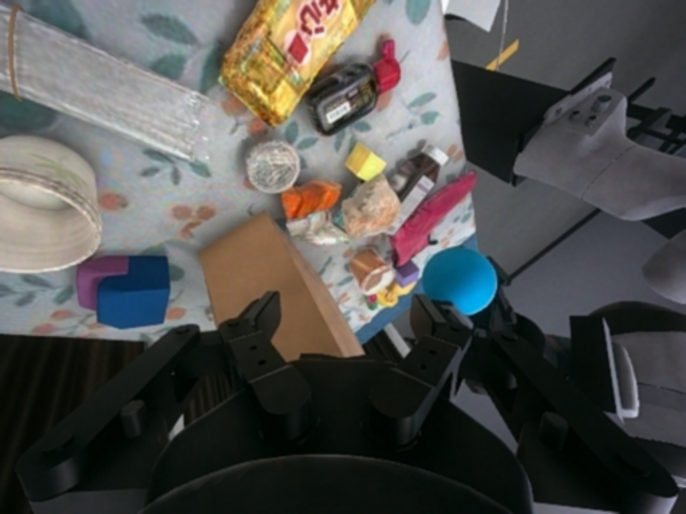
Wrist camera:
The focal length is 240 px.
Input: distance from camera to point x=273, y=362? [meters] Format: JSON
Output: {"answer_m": 0.075}
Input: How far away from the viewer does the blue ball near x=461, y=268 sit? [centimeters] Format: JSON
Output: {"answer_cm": 19.5}
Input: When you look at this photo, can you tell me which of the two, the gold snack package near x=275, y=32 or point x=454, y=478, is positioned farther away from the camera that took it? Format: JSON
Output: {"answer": "gold snack package near x=275, y=32"}
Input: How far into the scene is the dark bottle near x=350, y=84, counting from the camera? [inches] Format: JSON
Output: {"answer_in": 9.5}
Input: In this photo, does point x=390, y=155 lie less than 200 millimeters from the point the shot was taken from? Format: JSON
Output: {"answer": false}
